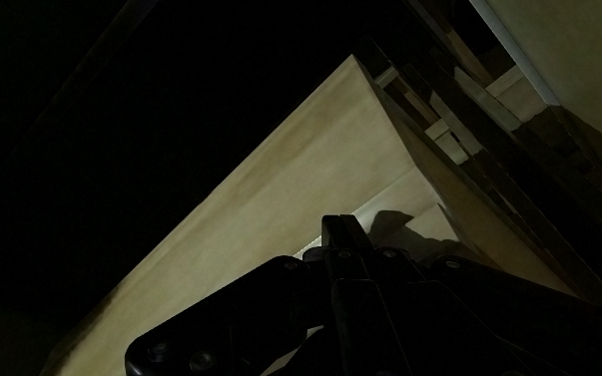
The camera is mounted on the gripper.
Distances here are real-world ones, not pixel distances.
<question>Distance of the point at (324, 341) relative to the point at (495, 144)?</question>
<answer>108.9 cm</answer>
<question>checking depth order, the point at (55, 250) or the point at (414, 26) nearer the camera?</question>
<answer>the point at (414, 26)</answer>
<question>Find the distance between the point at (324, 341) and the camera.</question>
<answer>8.4 cm</answer>
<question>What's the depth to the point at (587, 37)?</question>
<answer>17.7 cm</answer>
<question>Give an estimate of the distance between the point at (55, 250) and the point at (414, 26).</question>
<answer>125.2 cm</answer>
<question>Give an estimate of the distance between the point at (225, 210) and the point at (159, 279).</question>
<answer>10.4 cm</answer>
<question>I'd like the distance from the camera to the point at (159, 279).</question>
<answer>34.4 cm</answer>
